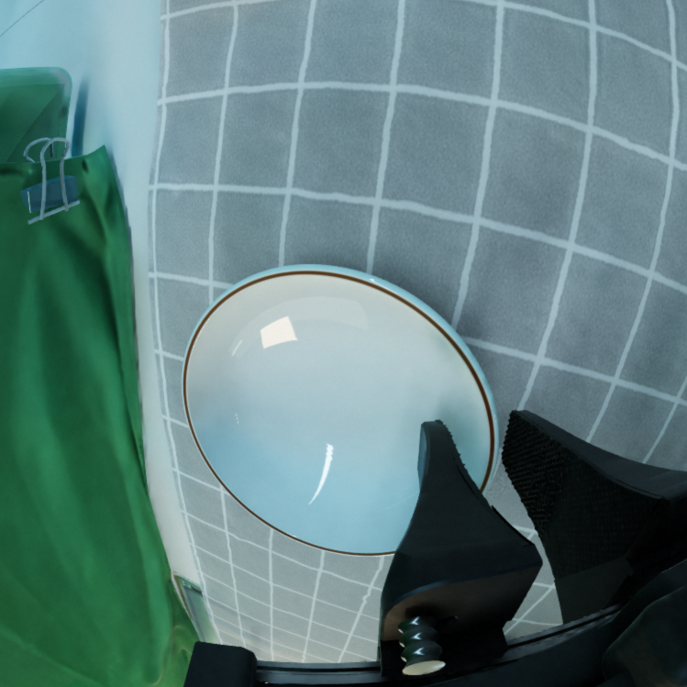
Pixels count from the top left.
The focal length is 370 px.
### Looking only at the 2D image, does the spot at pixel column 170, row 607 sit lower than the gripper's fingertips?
Yes.

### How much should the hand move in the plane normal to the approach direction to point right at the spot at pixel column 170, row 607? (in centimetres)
The gripper should go 23.9 centimetres left and 32.1 centimetres down.

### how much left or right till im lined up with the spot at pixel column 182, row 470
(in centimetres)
Just about 15.7 centimetres left.

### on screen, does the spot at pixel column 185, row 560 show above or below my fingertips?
In the camera image, the spot at pixel column 185, row 560 is below the fingertips.

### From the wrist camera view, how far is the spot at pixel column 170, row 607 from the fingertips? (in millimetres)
That's about 412 millimetres.

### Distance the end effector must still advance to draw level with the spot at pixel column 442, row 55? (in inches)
Estimated 1.6 inches.

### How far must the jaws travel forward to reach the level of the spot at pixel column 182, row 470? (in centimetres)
9.3 centimetres or so.

